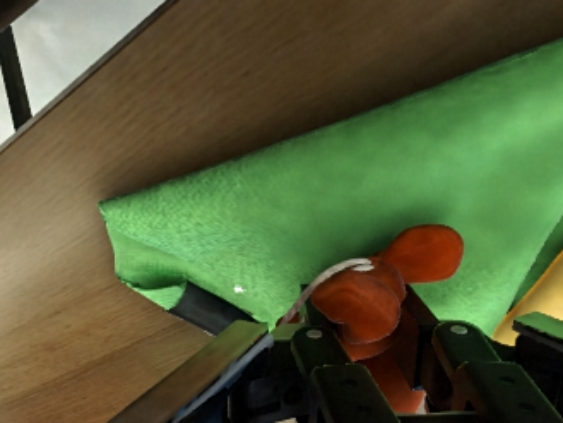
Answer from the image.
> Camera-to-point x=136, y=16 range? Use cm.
82.7 cm
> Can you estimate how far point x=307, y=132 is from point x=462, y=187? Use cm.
5.2 cm
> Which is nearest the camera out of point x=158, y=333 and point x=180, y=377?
Point x=180, y=377
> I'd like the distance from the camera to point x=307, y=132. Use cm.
16.0 cm
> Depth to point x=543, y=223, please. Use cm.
17.2 cm
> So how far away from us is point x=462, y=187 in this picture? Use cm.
15.9 cm
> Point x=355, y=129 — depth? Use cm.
15.2 cm
